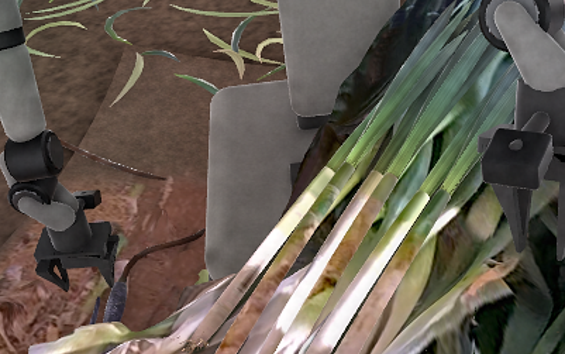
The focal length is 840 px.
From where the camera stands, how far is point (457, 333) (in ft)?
2.682

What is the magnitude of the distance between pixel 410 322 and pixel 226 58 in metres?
1.276

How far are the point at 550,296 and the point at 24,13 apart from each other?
6.133 ft

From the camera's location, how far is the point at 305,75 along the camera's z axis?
3.941 feet

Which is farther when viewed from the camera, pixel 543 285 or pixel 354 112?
pixel 354 112

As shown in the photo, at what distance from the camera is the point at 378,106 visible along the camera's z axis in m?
0.960

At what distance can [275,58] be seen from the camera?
1.980 meters

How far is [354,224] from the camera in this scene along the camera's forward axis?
856mm

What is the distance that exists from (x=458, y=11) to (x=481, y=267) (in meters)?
0.348

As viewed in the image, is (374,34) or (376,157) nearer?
(376,157)

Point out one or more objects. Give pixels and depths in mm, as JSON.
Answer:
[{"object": "green onion", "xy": [402, 88], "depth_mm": 958}]

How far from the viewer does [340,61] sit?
3.903 ft

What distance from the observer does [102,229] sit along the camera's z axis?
1.253 meters

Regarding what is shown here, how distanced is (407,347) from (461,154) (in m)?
0.221

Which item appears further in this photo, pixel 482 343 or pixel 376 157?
pixel 376 157

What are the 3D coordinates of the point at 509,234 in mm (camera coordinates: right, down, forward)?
(238, 61, 874)

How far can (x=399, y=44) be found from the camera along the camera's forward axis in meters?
1.073

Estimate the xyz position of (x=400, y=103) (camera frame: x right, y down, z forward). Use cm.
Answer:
(13.5, -8.4, 95.1)
